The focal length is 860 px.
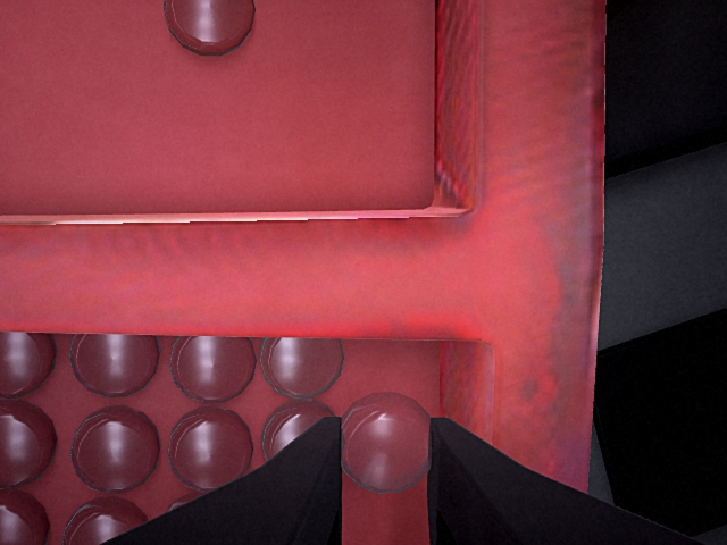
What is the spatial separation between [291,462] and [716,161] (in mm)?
766

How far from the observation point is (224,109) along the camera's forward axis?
14.1cm

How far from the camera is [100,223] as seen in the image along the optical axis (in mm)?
117

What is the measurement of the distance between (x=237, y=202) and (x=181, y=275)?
2.6 centimetres

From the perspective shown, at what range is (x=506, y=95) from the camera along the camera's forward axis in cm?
12.6

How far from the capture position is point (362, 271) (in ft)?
0.411

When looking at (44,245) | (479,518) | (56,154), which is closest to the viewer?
(479,518)

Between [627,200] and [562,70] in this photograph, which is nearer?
[562,70]

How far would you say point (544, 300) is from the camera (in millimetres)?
132

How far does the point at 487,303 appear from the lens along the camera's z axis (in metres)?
0.130

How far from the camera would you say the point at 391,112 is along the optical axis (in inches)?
5.73

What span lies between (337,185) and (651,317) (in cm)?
67.7

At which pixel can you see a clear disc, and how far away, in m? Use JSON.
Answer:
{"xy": [393, 442], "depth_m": 0.119}

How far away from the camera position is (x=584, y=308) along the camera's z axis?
0.438 ft

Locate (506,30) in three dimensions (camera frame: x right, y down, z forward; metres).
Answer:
(0.021, -0.035, 0.125)

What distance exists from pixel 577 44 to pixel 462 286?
40 mm

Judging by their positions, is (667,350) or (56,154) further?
(667,350)

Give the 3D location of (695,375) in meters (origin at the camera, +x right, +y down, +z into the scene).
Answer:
(0.300, 0.093, 0.774)
